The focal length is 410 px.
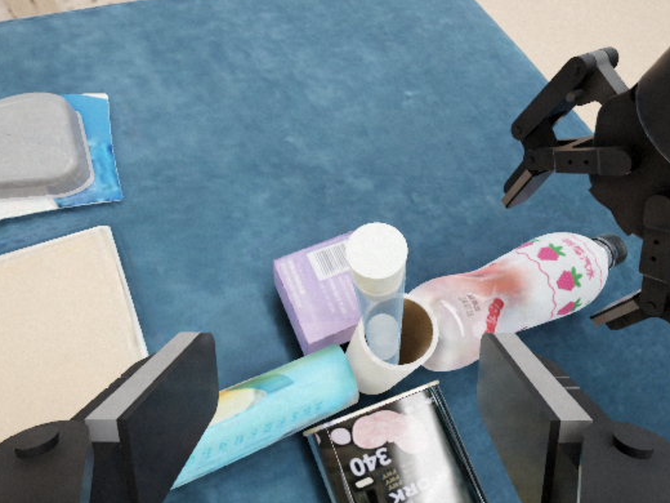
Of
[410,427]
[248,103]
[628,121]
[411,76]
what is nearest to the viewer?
[628,121]

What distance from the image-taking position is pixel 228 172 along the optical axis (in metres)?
0.389

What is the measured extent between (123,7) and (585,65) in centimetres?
48.7

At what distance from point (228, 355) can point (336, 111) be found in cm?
27.1

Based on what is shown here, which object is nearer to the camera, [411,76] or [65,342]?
[65,342]

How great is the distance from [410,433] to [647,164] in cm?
19.8

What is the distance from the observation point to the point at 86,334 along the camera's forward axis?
0.300 meters

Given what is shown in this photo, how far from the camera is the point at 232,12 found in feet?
1.605

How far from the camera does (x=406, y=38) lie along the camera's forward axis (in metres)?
0.504

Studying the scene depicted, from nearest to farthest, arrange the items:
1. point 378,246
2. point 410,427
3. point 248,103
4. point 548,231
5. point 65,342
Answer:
point 378,246
point 410,427
point 65,342
point 548,231
point 248,103

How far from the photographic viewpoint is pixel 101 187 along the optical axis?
0.365m

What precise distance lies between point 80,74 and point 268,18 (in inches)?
8.26

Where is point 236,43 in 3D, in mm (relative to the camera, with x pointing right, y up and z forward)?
(-107, 231, 467)

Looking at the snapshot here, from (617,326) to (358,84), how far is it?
13.96 inches

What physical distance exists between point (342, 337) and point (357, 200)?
14.3 centimetres

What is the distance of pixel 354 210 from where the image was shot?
1.259 ft

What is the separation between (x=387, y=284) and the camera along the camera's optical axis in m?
0.135

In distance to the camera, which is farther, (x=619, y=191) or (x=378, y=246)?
(x=619, y=191)

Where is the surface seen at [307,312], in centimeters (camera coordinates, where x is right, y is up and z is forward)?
(-1.8, -4.3, 28.6)

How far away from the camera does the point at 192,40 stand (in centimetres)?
46.1

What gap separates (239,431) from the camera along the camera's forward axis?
0.253 m

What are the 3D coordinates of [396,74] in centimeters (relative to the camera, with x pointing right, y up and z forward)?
(7.3, 20.5, 47.3)
